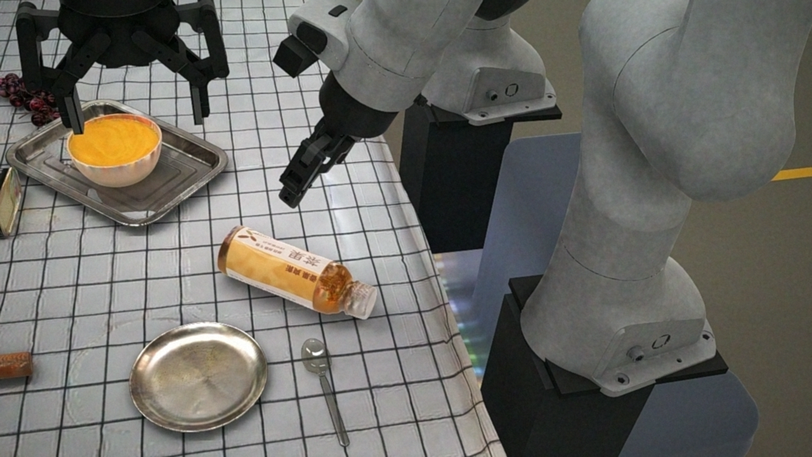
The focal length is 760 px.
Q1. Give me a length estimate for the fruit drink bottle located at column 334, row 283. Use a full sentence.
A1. Measured end to end, the fruit drink bottle located at column 334, row 283 is approximately 0.158 m.

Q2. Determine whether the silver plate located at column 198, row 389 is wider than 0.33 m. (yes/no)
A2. No.

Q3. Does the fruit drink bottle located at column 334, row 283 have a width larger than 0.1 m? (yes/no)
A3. No.

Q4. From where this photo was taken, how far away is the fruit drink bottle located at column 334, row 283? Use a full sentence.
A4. The fruit drink bottle located at column 334, row 283 has a depth from the camera of 0.836 m.

